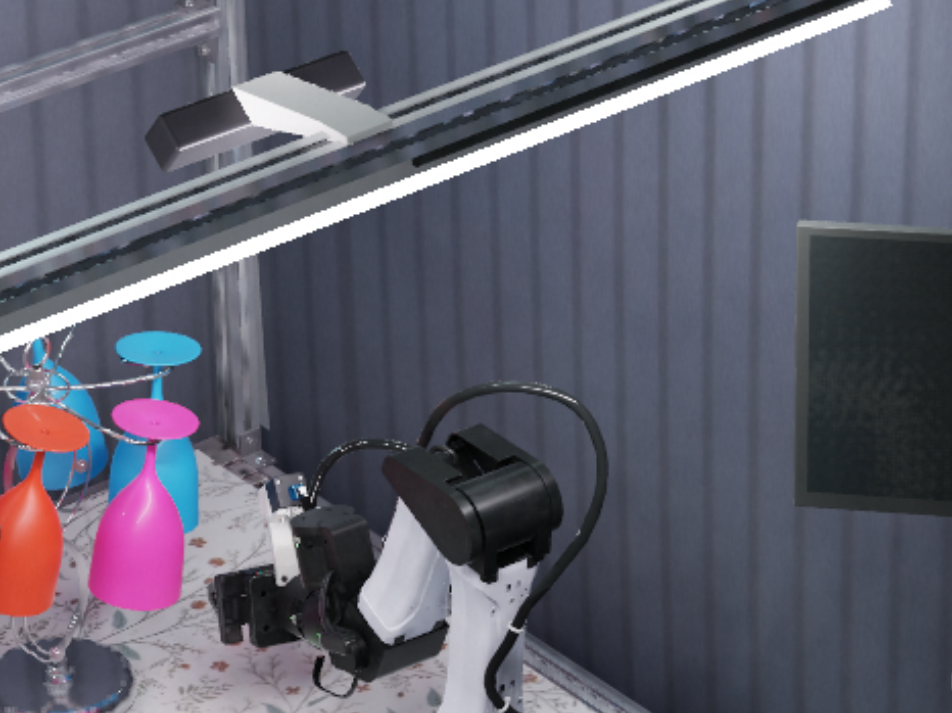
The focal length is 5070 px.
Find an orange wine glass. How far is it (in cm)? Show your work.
Location: (13, 591)
Opposite edges: (3, 614), (49, 407)
Apparent size = √((49 − 3)² + (614 − 407)²) = 212 px
Real size ≈ 18.3 cm
Depth = focal length × real size / apparent size = 5070 × 18.3 / 212 = 437.6 cm
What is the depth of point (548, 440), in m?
4.551
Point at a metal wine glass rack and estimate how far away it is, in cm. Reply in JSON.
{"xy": [60, 677], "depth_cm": 455.4}
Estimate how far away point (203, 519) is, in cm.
482.2
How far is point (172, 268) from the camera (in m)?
3.455
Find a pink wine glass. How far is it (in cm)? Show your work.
Location: (119, 552)
Opposite edges: (135, 478), (135, 610)
Apparent size = 610 − 478 = 132 px
Real size ≈ 11.6 cm
Depth = focal length × real size / apparent size = 5070 × 11.6 / 132 = 445.5 cm
